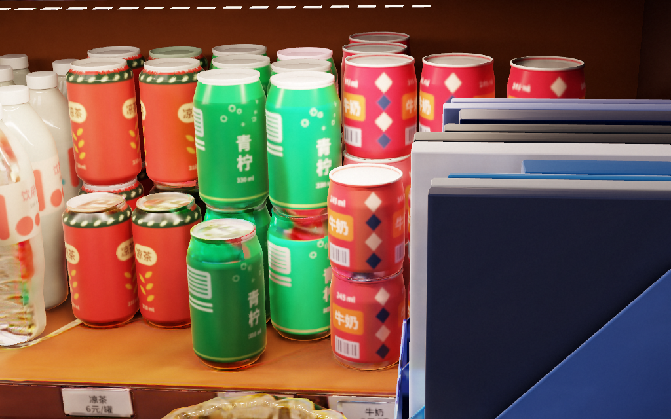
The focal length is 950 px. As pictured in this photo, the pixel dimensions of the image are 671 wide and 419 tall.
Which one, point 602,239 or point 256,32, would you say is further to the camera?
point 256,32

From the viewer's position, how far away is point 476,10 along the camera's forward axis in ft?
3.505

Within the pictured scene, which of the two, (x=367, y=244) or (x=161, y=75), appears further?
(x=161, y=75)

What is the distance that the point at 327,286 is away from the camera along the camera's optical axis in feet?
2.837

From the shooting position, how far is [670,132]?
0.575 meters

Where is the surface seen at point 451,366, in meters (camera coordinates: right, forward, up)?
(0.060, 0.496, -0.082)

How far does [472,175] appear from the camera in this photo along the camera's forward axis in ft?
1.628

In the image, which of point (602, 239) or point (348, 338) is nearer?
point (602, 239)

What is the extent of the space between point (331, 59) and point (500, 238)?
514mm

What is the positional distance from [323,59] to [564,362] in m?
0.527

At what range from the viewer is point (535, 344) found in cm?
48.7

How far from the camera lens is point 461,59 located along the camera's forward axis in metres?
0.847

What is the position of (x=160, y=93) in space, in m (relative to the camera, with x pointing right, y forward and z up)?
(-0.165, 0.901, 0.110)

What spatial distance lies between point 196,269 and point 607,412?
41.0 centimetres

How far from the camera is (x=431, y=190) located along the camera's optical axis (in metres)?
0.473

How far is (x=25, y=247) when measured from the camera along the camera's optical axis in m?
0.851

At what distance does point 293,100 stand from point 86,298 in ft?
0.930
